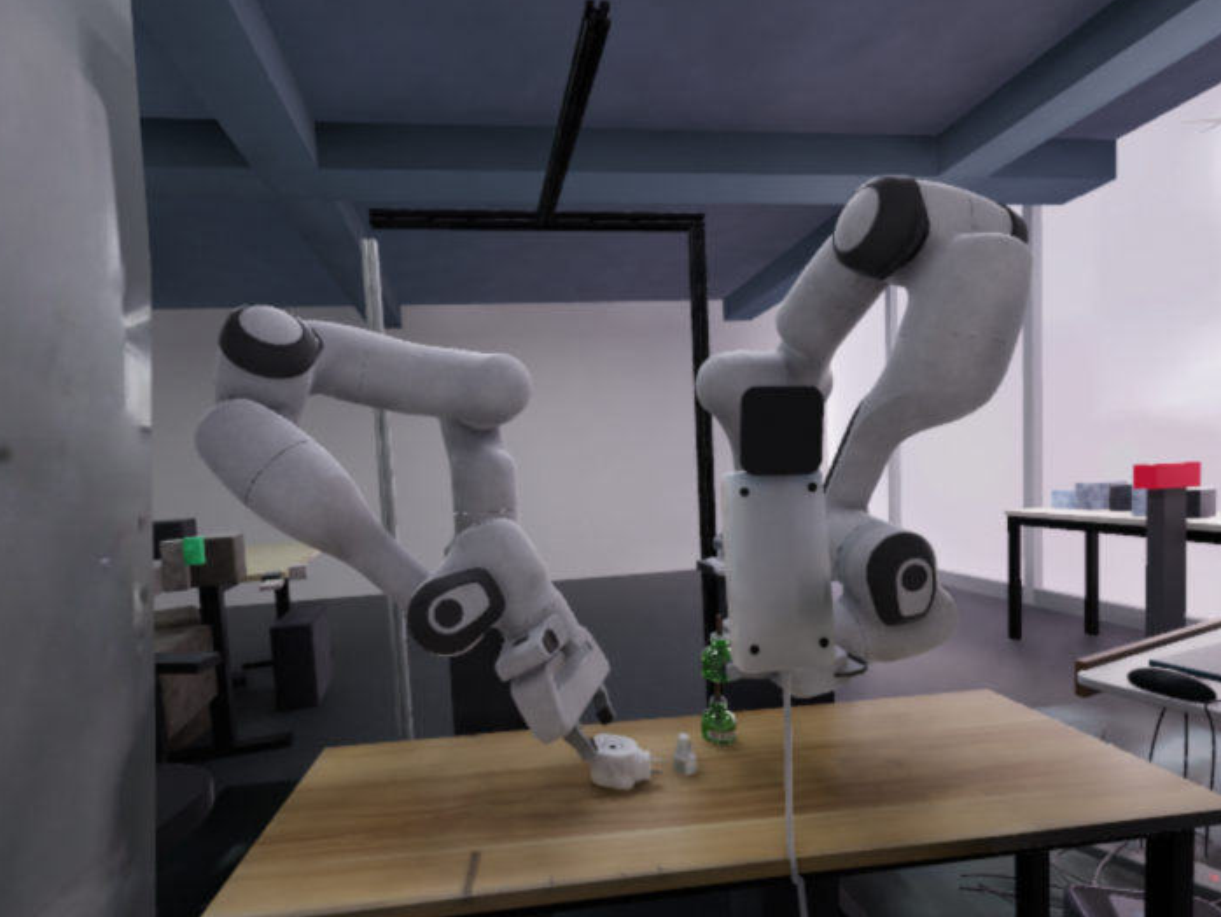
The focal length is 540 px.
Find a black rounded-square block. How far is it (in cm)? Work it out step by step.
Pixel: (793, 445)
Edges: (781, 387), (781, 475)
Size in the image = 475 - 387 = 88 px
Real size ~ 7.5 cm
Depth = focal length * real size / size in the image = 540 * 7.5 / 88 = 46.0 cm
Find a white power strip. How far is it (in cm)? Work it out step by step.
Pixel: (765, 620)
Edges: (771, 476), (784, 670)
Size in the image = sqrt((784 - 771)**2 + (670 - 476)**2) = 194 px
Real size ~ 17.3 cm
Depth = focal length * real size / size in the image = 540 * 17.3 / 194 = 48.2 cm
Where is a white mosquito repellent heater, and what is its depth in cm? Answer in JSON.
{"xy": [607, 769], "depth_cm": 61.9}
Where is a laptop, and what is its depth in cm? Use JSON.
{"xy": [1213, 662], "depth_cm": 91.0}
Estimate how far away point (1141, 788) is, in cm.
57.1
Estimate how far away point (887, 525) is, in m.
0.64
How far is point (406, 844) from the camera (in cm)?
54.8
